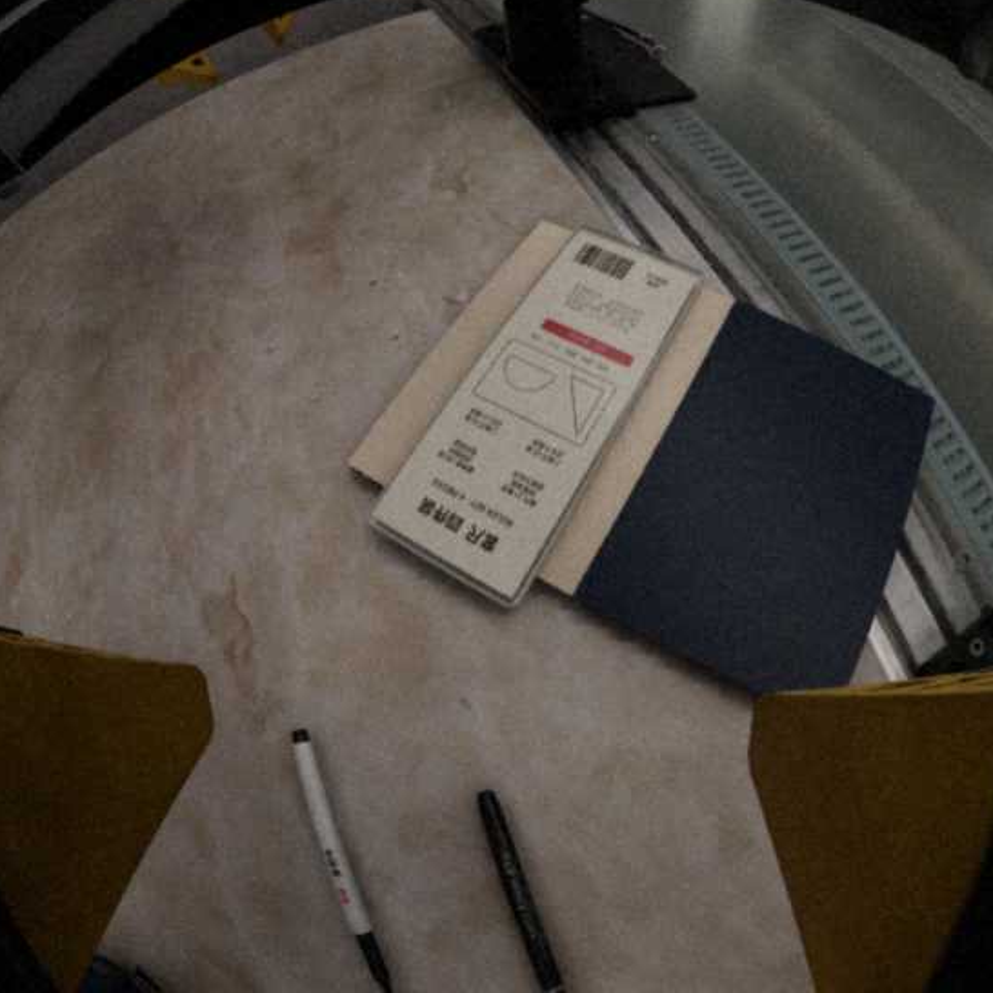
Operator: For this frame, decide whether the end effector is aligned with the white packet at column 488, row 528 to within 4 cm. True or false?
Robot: true
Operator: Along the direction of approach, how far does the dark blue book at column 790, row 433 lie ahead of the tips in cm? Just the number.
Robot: 17.7
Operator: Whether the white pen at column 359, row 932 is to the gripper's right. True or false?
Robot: false
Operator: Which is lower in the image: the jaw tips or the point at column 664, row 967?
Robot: the point at column 664, row 967
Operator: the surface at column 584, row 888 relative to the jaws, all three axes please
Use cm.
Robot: right: 2.4, down: 13.5 and forward: 10.9
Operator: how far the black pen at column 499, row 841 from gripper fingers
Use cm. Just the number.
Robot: 15.4
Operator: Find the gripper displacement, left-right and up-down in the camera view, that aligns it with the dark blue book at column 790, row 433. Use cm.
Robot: right: 12.3 and up: 5.8
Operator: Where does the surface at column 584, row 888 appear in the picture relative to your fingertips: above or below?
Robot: below
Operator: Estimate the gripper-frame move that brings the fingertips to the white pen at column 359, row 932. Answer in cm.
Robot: left: 7.3, down: 15.7 and forward: 8.8
